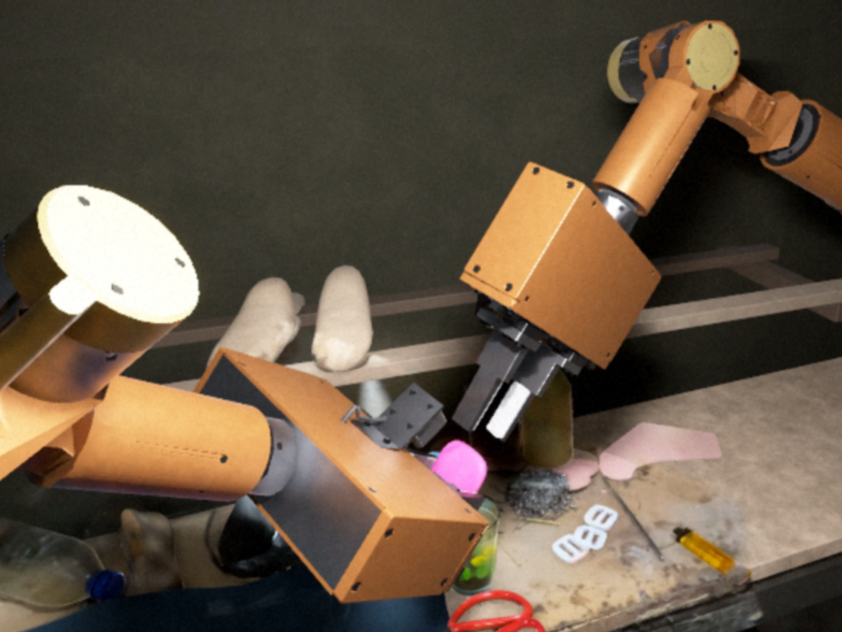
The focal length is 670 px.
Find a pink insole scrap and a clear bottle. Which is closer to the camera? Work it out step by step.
Pink insole scrap: pixel (575, 479), depth ≈ 93.8 cm
Clear bottle: pixel (43, 575), depth ≈ 75.5 cm
Depths: 75.5 < 93.8
Closer: clear bottle
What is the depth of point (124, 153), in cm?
82.4
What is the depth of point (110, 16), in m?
0.77
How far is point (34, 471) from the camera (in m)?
0.23
